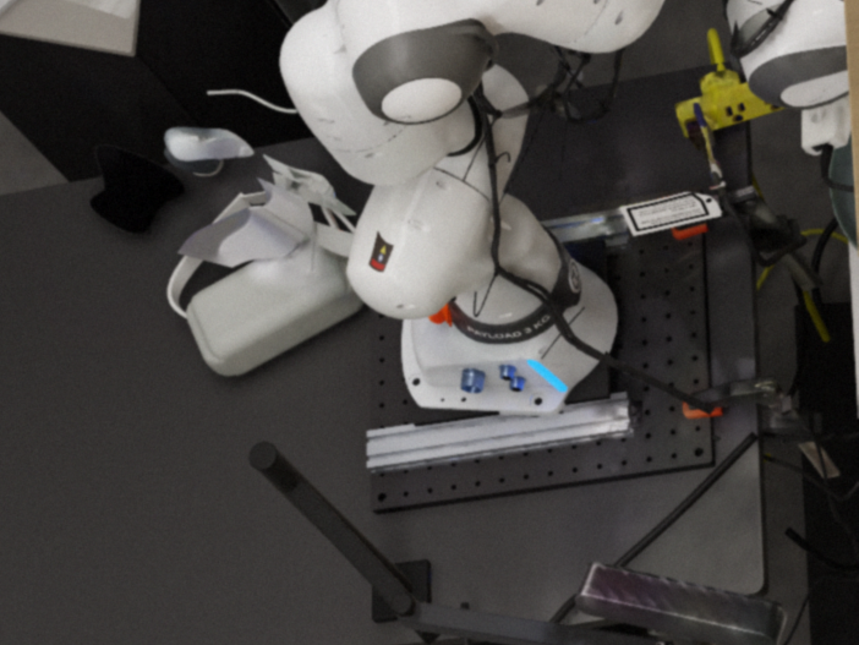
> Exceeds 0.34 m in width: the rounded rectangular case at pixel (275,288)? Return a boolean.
false
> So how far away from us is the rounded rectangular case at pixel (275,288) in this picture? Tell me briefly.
Along the camera's viewing axis, the rounded rectangular case at pixel (275,288) is 4.03 m out.
